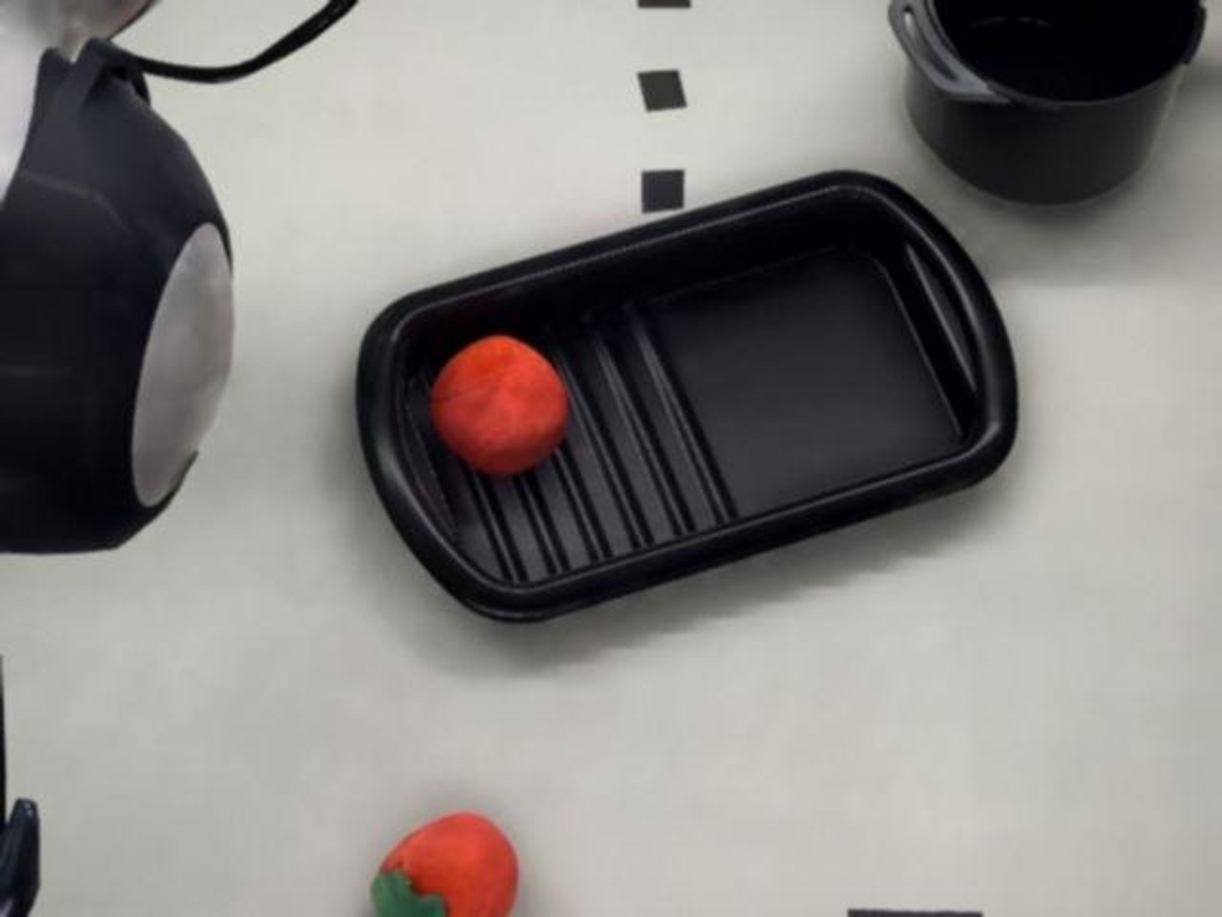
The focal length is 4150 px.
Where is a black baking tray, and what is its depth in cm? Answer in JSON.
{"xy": [831, 335], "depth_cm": 167.8}
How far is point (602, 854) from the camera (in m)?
1.564
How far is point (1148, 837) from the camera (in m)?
1.576
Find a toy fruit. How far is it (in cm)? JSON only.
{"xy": [499, 413], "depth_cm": 160.2}
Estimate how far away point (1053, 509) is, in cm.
164.5
